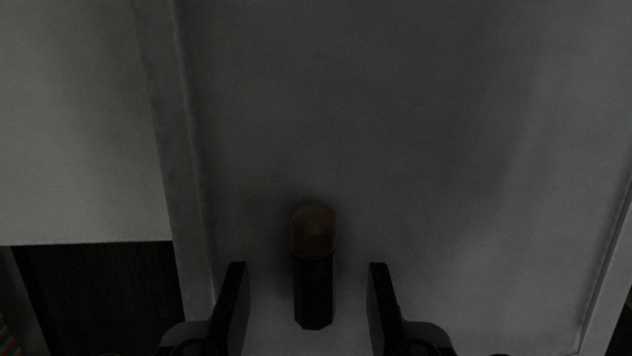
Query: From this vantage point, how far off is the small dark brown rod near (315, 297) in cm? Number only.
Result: 14.6
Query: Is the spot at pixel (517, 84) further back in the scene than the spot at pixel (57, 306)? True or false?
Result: False.
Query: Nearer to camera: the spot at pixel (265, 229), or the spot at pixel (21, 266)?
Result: spot at pixel (265, 229)
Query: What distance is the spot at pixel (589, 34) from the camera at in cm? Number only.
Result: 12.7
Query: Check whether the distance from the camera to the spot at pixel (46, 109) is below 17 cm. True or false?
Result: False.
